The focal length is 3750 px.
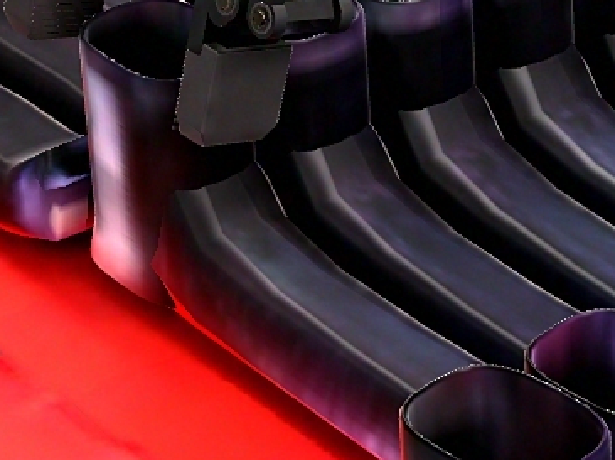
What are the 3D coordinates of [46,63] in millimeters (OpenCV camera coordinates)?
(-53, -34, 759)

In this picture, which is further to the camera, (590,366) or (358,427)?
(358,427)

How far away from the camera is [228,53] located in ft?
2.17

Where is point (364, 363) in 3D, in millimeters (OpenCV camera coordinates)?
(10, 23, 658)

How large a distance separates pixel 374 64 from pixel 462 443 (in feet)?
0.44

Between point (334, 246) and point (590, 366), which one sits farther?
point (334, 246)

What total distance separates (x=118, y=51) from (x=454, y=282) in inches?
3.17

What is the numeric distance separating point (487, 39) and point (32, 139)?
0.09 metres

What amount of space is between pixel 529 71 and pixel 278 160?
0.06m

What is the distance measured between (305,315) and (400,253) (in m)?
0.03

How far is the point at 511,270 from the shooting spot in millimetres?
685

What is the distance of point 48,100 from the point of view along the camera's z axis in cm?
75.3

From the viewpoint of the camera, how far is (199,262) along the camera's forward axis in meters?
0.69

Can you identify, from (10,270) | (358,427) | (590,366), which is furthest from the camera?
(10,270)

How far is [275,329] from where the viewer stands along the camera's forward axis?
67.5cm

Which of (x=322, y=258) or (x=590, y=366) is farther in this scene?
(x=322, y=258)

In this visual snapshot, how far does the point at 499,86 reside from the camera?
0.73m

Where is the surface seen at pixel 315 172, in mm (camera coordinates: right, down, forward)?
(2, -11, 701)

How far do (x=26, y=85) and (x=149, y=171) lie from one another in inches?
3.04

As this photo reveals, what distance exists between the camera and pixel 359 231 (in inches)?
27.35

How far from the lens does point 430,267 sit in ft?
2.25

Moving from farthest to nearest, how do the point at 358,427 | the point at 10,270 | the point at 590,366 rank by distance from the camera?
the point at 10,270
the point at 358,427
the point at 590,366

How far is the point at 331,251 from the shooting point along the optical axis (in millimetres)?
697
